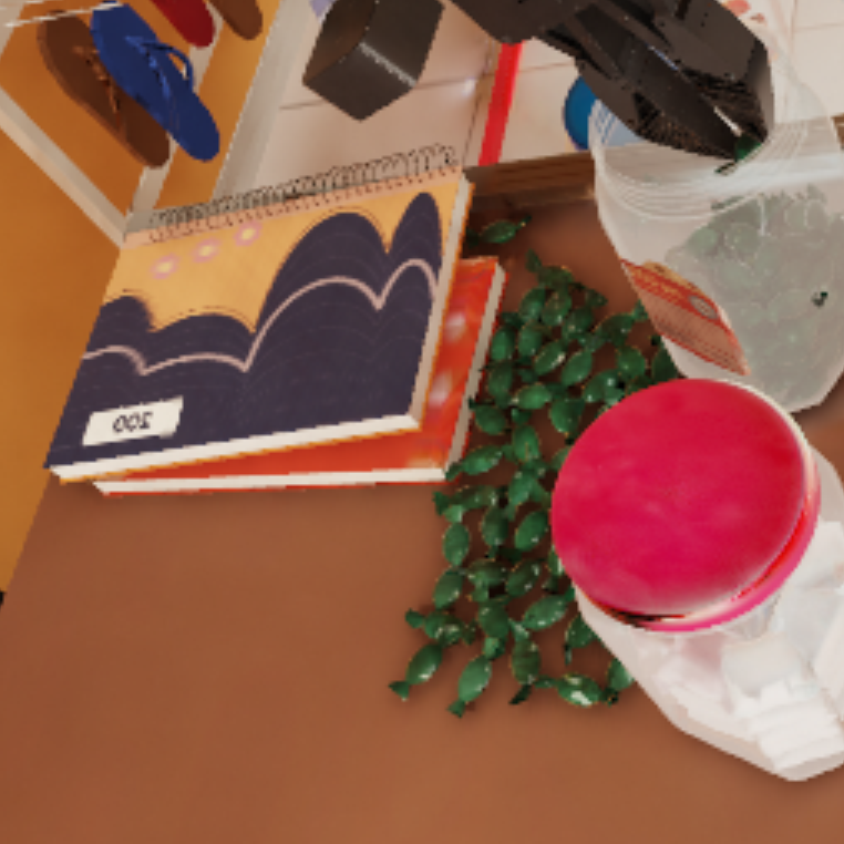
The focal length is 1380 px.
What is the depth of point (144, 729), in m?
0.852
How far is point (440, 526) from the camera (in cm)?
85.5
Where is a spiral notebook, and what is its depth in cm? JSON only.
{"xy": [323, 340], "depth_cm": 90.9}
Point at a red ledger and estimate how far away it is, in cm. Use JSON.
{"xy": [486, 274], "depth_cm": 92.1}
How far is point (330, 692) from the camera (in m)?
0.820
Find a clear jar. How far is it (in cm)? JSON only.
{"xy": [799, 726], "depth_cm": 63.2}
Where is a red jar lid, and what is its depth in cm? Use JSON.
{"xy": [639, 546], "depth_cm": 56.4}
